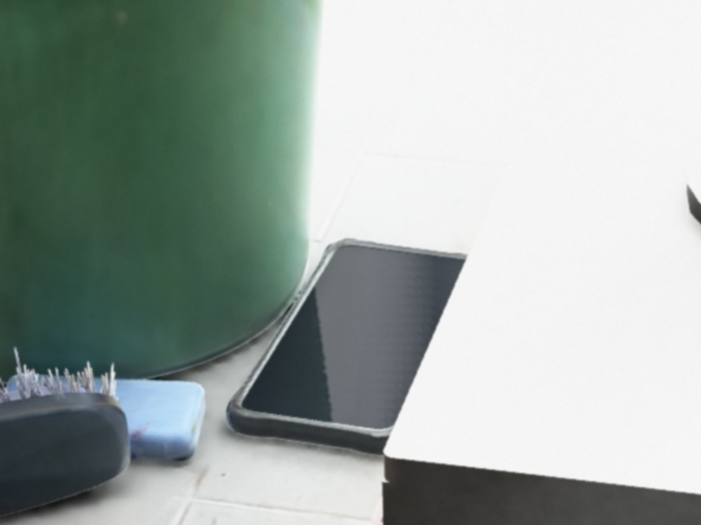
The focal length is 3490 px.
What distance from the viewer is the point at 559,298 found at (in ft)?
3.21

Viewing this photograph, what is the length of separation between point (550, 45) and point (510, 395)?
112.0 cm

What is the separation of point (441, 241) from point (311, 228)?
2.79 inches

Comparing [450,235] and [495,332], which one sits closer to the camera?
[495,332]

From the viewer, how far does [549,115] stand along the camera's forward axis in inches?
42.28

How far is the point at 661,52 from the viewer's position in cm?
110.9

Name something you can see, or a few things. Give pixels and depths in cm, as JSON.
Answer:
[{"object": "dark grey scrub brush", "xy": [7, 468], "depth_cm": 161.5}]

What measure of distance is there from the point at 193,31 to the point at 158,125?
50 millimetres

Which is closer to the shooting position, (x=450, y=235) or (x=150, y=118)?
(x=150, y=118)

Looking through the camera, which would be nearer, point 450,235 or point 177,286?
point 177,286

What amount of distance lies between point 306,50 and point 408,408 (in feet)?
2.60

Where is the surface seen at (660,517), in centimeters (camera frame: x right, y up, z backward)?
(8.0, -6.5, -90.0)

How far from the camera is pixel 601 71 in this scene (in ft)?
3.60

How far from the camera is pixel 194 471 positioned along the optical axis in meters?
1.66

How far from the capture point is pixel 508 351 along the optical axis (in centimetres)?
95.5

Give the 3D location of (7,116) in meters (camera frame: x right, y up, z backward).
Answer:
(-0.161, 0.068, -1.635)

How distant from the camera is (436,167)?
6.289 feet

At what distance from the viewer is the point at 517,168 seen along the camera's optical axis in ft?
3.43
